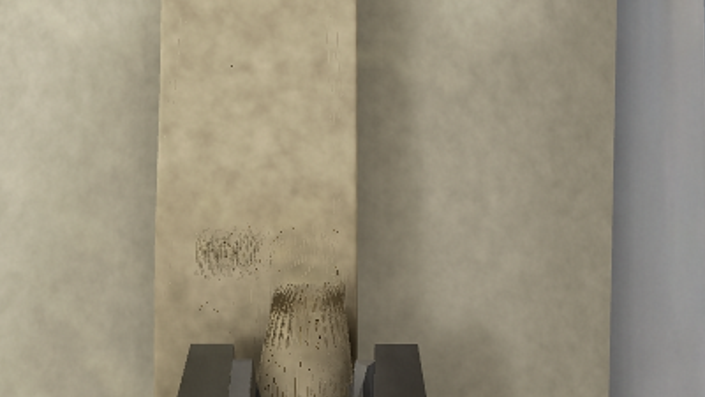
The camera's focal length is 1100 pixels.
* **which nearer the surface at (111,198) vs the surface at (351,209):** The surface at (351,209)
* **camera depth of the surface at (341,74):** 5 in
* **the surface at (316,64) depth estimate:** 5 in
* **Euclidean the surface at (111,198)–the surface at (351,209):** 2 in
* **sensor-to-surface at (563,163) distance:** 7 in
